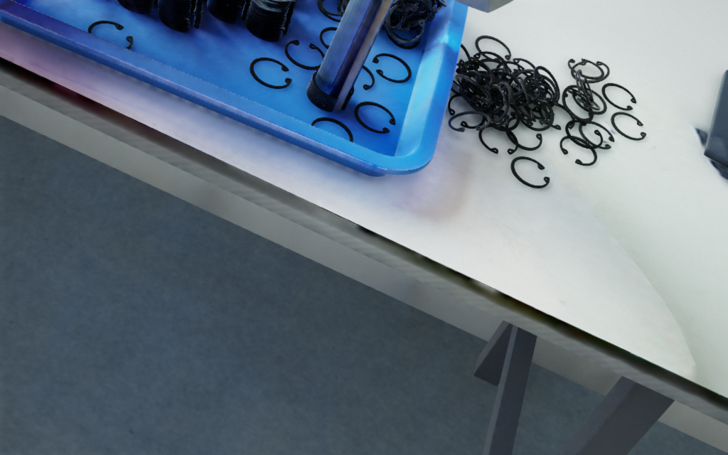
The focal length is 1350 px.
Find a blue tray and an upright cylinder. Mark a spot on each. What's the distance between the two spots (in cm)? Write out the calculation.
Blue tray: at (207, 65), depth ≈ 108.5 cm
Upright cylinder: at (348, 59), depth ≈ 107.0 cm
Gap across the image ≈ 11.3 cm
Depth gap = 108.5 − 107.0 = 1.5 cm
Total distance = √(gap across the image² + depth gap²) = √(11.3² + 1.5²) = 11.4 cm
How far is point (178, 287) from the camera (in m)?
1.90
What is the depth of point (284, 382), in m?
1.86
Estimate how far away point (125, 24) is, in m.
1.08
